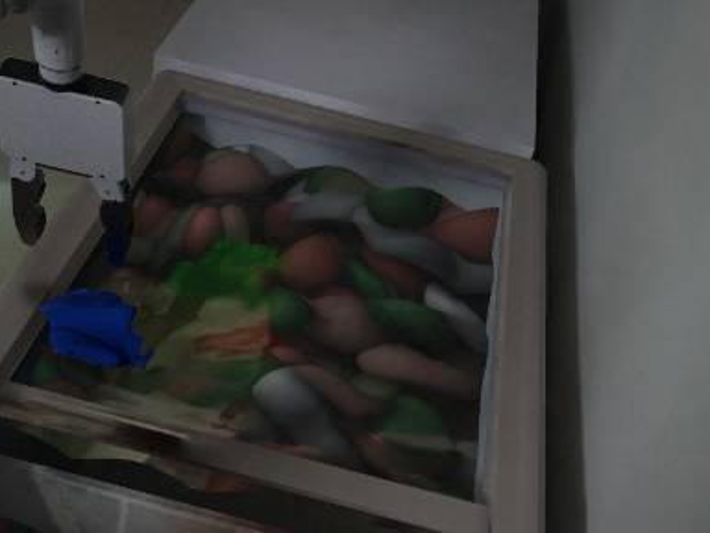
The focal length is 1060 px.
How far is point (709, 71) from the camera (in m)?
1.338
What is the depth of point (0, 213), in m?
3.025
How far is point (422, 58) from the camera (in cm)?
230.7
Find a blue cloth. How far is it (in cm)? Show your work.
Pixel: (97, 339)
Edge pixels: (52, 344), (134, 316)
Span in pixels = sqrt((134 - 52)^2 + (344 - 316)^2) = 87 px
Actual span ≈ 11.3 cm
Distance = focal length * actual span / span in pixels = 1060 * 11.3 / 87 = 137.7 cm
